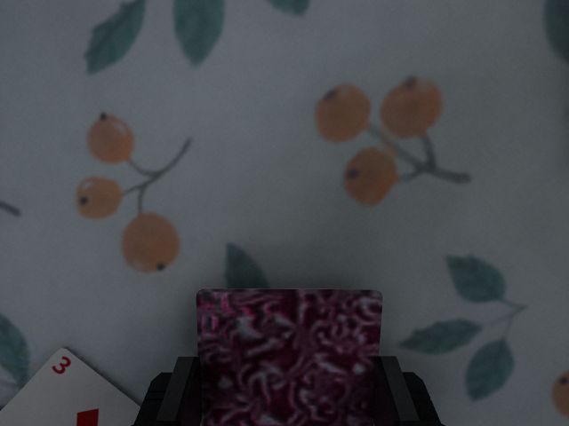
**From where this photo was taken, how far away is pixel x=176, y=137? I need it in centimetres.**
~20.8 cm.

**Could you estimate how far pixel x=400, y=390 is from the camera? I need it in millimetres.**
~169 mm.

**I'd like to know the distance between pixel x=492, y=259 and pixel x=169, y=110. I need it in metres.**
~0.128 m.

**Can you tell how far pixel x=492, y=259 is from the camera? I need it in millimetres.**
~217 mm.

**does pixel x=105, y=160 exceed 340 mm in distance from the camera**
No.

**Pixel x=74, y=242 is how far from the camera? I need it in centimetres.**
~21.8 cm.

